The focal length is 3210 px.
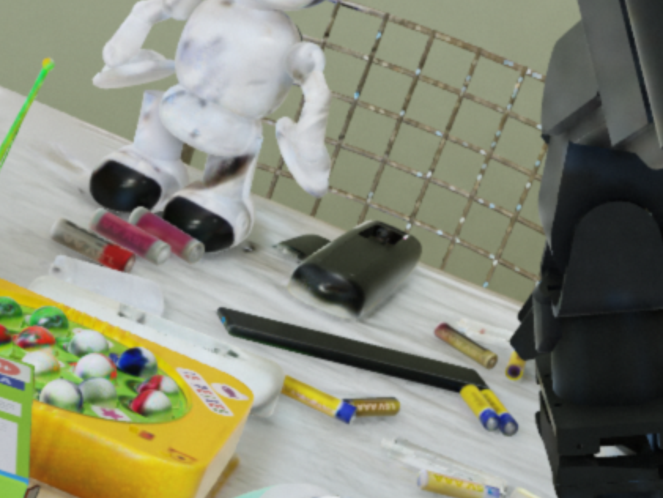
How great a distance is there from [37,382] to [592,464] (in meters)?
0.256

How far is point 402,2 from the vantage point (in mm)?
3526

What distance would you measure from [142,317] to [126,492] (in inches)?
9.27

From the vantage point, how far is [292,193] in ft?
11.779

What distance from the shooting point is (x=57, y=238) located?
178.0cm

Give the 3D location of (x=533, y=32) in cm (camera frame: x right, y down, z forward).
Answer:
(22.0, -23.6, 351.8)

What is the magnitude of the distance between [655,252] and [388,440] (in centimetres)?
26.8

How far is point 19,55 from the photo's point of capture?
141.34 inches

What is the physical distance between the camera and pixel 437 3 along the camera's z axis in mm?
3523

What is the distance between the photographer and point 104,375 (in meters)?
1.496

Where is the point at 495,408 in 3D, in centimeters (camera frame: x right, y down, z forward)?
(9.0, 8.8, 176.7)

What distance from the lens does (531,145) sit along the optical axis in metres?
3.547

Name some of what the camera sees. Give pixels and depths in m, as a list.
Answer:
- white robot toy (244, 81): 1.853 m
- black handheld gadget (345, 268): 1.867 m

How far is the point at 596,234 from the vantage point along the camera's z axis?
4.703 feet
